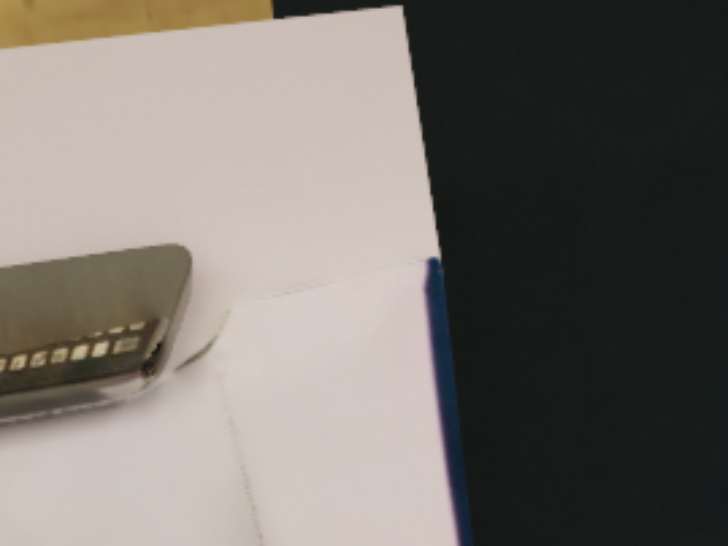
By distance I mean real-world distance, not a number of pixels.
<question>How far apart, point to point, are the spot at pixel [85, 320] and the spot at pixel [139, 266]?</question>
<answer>~0.04 m.</answer>
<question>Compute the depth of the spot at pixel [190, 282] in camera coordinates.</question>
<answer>~1.90 m.</answer>
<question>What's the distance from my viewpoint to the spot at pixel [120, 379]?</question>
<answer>~1.86 m.</answer>
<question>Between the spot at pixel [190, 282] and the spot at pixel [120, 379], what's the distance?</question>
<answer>~0.07 m.</answer>
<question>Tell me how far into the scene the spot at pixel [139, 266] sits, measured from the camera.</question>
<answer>~1.89 m.</answer>
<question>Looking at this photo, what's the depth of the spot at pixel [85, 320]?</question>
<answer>~1.87 m.</answer>
